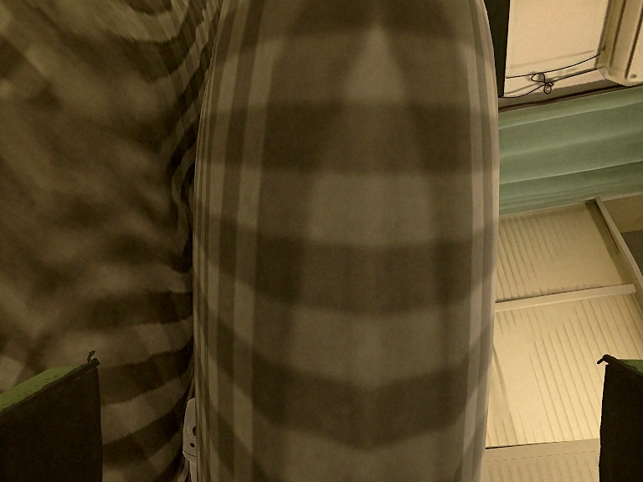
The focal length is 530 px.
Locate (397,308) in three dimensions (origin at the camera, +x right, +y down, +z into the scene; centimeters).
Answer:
(1.2, 1.0, 8.2)

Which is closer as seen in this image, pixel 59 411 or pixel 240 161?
pixel 59 411

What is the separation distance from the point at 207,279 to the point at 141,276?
0.114 metres

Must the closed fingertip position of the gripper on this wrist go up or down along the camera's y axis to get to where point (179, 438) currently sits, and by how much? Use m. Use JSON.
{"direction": "down", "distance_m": 0.063}

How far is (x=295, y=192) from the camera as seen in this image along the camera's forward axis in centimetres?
8.4

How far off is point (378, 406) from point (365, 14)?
0.059 m

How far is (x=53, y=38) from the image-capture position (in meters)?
0.196

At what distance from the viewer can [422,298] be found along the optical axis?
0.084m

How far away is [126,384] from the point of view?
0.722ft

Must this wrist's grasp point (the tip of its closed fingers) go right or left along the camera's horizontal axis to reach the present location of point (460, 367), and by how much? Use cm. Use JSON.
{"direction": "right", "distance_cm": 1.9}

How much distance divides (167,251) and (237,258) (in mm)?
144

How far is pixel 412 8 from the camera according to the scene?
0.270ft

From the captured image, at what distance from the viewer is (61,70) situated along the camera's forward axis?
197 mm

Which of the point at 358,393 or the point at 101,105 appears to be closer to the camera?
the point at 358,393

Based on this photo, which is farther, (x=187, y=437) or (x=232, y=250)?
(x=187, y=437)

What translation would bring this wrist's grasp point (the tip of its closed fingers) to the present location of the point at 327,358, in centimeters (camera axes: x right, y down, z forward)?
(-0.4, -1.1, -2.1)

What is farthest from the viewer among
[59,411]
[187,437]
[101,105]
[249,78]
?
[187,437]

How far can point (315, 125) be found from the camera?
3.25 inches

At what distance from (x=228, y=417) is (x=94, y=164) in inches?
5.30

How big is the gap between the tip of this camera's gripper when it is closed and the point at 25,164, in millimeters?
147

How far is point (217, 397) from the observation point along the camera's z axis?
116 mm

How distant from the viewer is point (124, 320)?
0.716 ft

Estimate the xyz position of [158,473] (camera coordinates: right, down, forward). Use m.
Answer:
(-0.072, 0.103, 0.236)

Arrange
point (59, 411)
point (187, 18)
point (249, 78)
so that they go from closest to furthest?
point (59, 411) < point (249, 78) < point (187, 18)

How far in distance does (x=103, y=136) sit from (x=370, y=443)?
0.565 feet

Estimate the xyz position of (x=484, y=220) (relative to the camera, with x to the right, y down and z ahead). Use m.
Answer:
(0.031, -0.004, 0.101)
